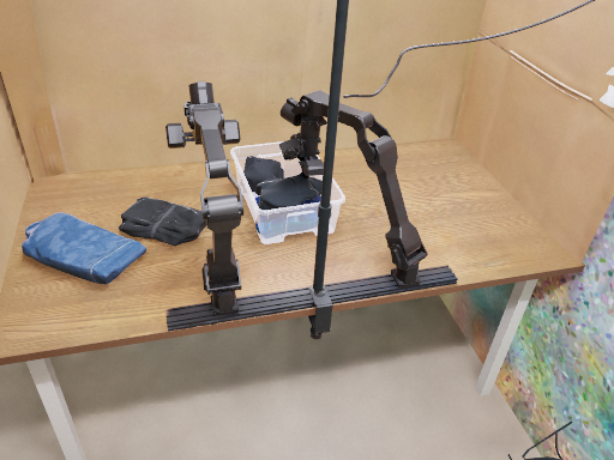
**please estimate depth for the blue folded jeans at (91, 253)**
Approx. 1.50 metres.

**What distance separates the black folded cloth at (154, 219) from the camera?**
Approx. 1.65 metres.

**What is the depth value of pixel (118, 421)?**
Approx. 1.99 metres.

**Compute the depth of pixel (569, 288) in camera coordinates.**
Approx. 1.72 metres.

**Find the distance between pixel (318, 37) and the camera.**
Approx. 1.83 metres.

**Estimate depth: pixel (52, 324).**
Approx. 1.35 metres.

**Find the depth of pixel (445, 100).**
Approx. 2.12 metres.

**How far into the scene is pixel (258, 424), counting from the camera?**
Approx. 2.01 metres.

